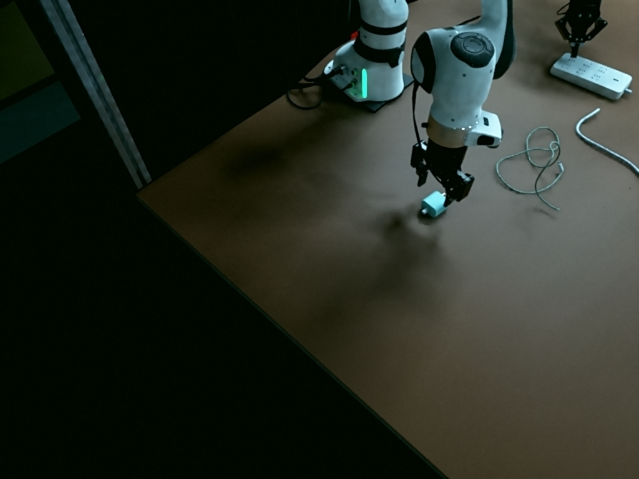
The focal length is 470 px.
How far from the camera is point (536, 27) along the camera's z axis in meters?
1.438

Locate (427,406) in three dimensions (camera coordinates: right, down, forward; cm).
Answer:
(18.4, 28.5, 80.6)

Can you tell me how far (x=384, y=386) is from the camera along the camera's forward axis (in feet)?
2.716

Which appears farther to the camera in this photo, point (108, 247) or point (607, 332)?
point (108, 247)

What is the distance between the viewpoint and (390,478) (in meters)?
1.419

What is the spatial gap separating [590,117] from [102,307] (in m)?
1.705

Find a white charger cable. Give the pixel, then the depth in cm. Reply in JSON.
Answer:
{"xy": [537, 193], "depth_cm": 102.6}

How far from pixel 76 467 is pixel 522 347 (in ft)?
4.482

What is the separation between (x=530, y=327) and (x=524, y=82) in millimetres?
737

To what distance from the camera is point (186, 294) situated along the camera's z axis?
5.892ft

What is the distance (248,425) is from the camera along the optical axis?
1.517 meters

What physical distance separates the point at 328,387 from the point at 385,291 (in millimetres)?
761

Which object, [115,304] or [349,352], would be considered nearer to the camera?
[349,352]

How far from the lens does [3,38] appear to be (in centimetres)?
151.8

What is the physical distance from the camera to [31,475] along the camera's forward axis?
1451mm

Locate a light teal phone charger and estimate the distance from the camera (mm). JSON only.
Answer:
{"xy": [435, 205], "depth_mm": 1017}

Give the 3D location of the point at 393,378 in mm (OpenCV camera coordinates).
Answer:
(130, 246, 835)

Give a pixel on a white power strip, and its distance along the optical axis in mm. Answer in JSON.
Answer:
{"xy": [614, 80], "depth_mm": 1242}

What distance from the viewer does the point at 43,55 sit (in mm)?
1457

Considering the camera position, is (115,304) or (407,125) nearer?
(407,125)
